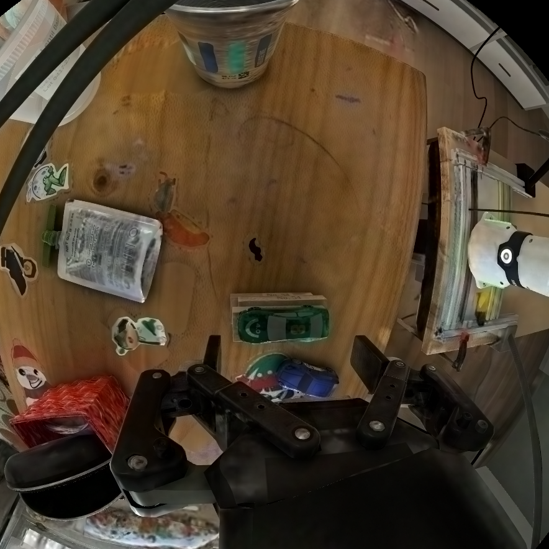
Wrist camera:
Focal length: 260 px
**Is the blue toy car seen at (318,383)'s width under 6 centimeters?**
Yep

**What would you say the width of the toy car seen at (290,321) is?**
2.6 centimeters

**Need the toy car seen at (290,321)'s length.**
7.0 centimeters

